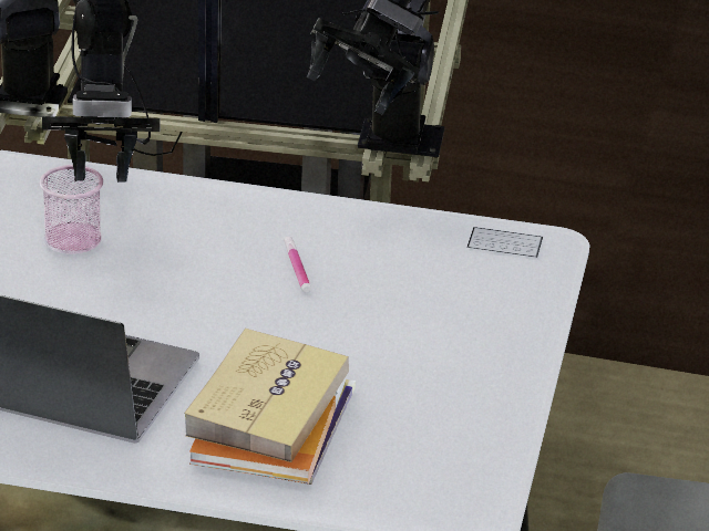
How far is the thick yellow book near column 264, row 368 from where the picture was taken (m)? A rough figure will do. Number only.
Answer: 3.2
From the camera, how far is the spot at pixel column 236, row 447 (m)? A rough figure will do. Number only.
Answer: 3.1
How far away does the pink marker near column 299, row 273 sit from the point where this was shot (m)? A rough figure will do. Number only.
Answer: 3.4
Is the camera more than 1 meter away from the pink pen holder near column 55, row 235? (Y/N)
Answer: Y
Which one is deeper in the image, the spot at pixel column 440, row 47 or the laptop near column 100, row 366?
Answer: spot at pixel column 440, row 47
